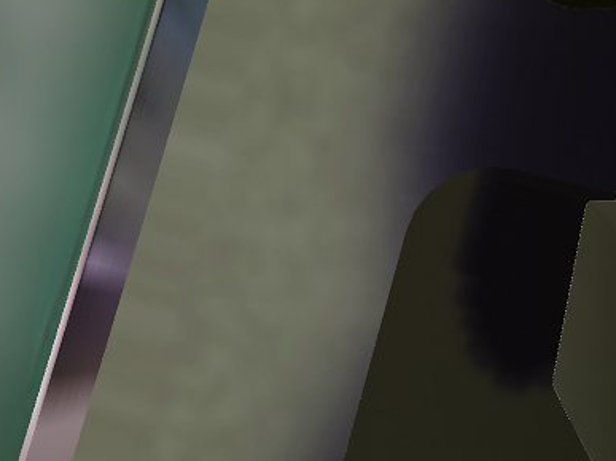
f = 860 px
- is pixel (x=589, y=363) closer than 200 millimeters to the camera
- Yes.
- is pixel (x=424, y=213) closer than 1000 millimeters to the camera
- Yes.
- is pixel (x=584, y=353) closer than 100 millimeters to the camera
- Yes.
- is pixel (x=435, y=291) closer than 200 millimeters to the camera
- No.
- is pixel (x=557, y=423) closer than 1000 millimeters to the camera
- Yes.
